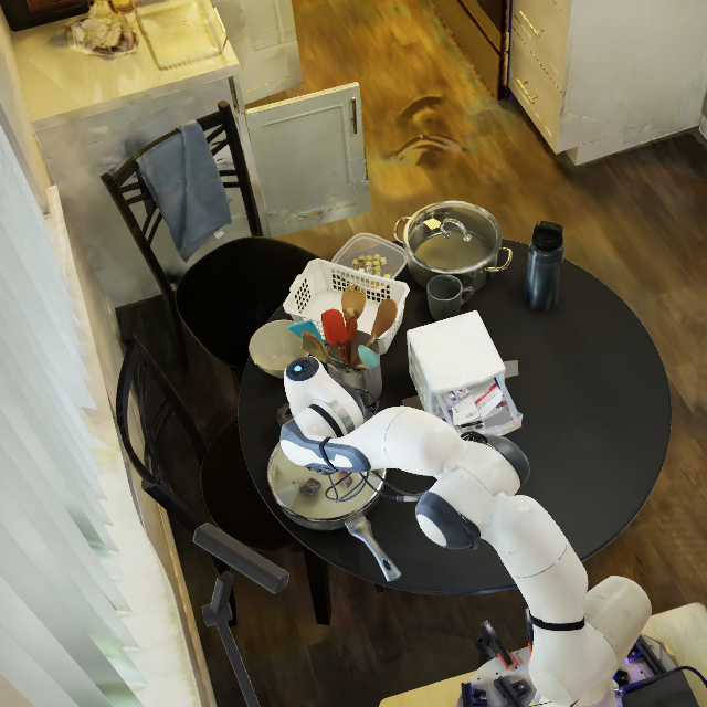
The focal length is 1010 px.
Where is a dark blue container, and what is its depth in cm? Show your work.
Pixel: (547, 285)
Opposite edges: (526, 276), (560, 280)
Span in pixels = √((560 - 526)² + (280 - 276)²) = 34 px
Physical span ≈ 8.3 cm
Depth = focal length · physical span / span in pixels = 1010 · 8.3 / 34 = 246.6 cm
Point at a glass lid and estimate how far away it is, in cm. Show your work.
Pixel: (436, 241)
Opposite edges: (403, 237), (501, 237)
Span in pixels = 501 - 403 = 98 px
Physical span ≈ 25.4 cm
Depth = focal length · physical span / span in pixels = 1010 · 25.4 / 98 = 261.8 cm
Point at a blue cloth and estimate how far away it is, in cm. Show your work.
Pixel: (193, 175)
Opposite edges: (145, 207), (220, 179)
Span in pixels = √((220 - 145)² + (207 - 179)²) = 80 px
Physical span ≈ 24.8 cm
Depth = focal length · physical span / span in pixels = 1010 · 24.8 / 80 = 313.1 cm
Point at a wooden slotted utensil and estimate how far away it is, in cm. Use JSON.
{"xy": [357, 304], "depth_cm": 240.6}
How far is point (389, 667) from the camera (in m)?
2.867
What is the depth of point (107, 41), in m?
3.170
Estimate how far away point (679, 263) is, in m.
3.663
